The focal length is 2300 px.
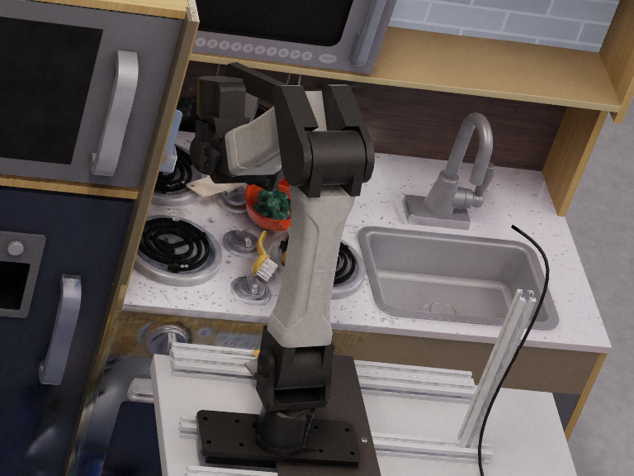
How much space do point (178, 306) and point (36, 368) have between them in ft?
0.701

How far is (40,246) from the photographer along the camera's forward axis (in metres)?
2.901

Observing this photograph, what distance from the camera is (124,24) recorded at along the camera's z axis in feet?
8.867

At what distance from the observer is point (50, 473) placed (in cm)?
317.5

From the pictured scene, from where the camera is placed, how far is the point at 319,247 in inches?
104.45

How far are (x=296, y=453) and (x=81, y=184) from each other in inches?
16.88

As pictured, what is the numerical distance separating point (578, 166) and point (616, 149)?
136.6cm

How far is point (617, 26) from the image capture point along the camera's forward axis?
321.6 cm

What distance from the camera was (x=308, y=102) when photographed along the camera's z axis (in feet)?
8.667

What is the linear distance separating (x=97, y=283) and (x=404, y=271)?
50.7 cm

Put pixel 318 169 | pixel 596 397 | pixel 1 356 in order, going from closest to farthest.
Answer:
pixel 318 169 → pixel 1 356 → pixel 596 397

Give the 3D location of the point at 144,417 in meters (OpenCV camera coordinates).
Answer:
(-0.234, 0.244, 3.132)

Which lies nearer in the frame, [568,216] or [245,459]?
[245,459]

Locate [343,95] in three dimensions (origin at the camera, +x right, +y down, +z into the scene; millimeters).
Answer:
(30, -165, 2667)

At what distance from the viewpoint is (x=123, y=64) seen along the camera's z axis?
2710 mm

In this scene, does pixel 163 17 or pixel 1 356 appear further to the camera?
pixel 1 356

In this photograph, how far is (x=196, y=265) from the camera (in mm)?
3038

